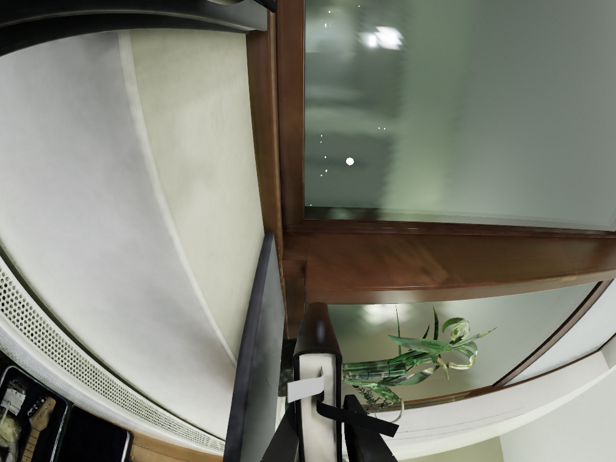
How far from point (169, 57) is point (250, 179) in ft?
0.439

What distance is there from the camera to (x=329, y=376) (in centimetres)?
8.1

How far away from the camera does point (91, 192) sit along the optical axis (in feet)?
0.268

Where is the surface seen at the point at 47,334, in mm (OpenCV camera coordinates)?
(-233, 93, 146)

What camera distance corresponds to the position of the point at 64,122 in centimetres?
6.3

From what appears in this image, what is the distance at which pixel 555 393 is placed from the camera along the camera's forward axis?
0.637 metres

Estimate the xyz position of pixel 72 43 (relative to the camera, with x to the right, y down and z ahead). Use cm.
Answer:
(-7.4, -5.9, 4.6)

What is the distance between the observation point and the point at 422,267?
288 millimetres

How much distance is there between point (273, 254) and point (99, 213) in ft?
0.610

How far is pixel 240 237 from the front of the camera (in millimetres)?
184

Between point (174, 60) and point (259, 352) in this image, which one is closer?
point (174, 60)

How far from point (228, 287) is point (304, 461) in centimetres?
10.9

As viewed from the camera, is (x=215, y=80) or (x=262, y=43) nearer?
(x=215, y=80)

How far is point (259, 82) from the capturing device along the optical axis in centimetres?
17.9

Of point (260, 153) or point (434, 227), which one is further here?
point (434, 227)

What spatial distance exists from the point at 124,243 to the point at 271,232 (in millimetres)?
174

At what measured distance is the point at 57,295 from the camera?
13.9 cm
